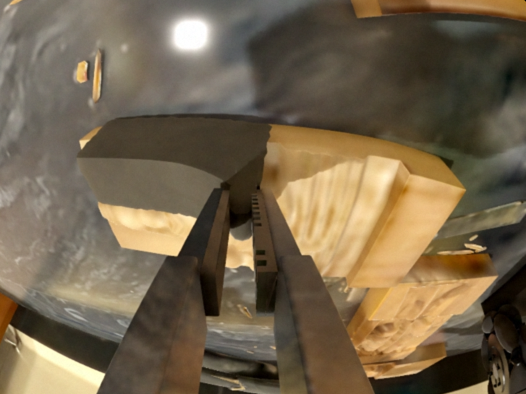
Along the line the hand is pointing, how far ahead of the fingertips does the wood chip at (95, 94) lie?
Roughly 5.4 centimetres.
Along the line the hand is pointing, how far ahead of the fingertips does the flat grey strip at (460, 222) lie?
Roughly 4.5 centimetres.
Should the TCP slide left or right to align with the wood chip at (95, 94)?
Left.
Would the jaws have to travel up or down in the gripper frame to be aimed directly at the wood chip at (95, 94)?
Up.
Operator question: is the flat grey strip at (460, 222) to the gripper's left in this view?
no
